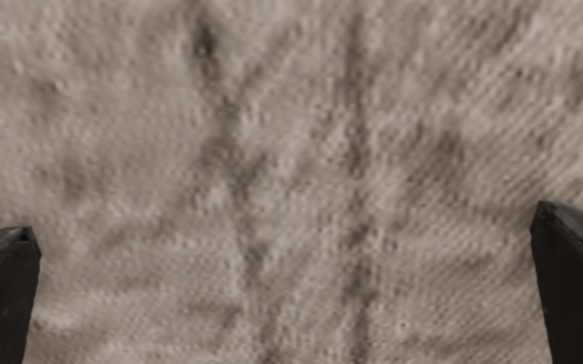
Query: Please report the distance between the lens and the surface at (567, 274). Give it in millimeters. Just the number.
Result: 75
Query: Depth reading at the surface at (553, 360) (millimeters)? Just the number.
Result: 78
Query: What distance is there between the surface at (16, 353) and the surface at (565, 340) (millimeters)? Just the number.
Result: 66
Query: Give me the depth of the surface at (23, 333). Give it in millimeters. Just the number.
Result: 83
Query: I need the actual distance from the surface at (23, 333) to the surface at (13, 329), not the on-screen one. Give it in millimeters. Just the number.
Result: 3
